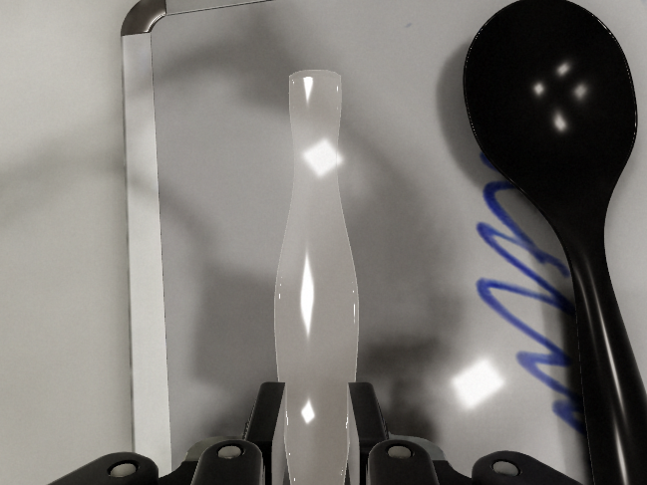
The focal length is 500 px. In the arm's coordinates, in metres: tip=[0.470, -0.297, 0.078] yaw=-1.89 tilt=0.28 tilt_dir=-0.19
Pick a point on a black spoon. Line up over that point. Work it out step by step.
Black spoon: pixel (538, 52)
Where the gripper would land: (320, 402)
Error right in the image: about 0.081 m
Error up in the image: about 0.122 m
Image right, in the arm's axes = (cos(yaw), sin(yaw)) = (cos(-1.89), sin(-1.89)) = (-0.314, -0.949)
Image up, in the arm's axes = (-sin(yaw), cos(yaw)) = (0.949, -0.314)
Move = error right * image right + error up * image up = 0.081 * (-0.314, -0.949) + 0.122 * (0.949, -0.314) = (0.090, -0.115) m
Target = tip + move = (0.470, -0.297) + (0.090, -0.115) = (0.560, -0.412) m
Length of the move = sqrt(0.090^2 + (-0.115)^2) = 0.146 m
Already lined up (within 0.02 m)? 0.146 >= 0.02, so no
